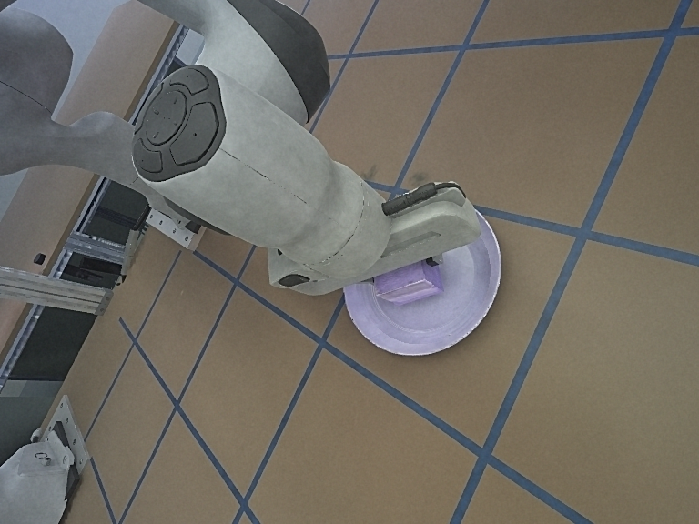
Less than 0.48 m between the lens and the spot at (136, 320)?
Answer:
no
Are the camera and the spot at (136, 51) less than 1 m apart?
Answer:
no
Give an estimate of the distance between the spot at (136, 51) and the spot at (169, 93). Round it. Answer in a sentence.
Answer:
That's roughly 1.83 m.
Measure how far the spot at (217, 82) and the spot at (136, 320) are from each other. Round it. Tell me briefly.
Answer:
Best guess: 0.81 m.
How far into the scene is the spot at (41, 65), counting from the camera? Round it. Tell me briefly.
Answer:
Looks like 0.51 m.
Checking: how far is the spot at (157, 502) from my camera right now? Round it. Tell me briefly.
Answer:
0.60 m.
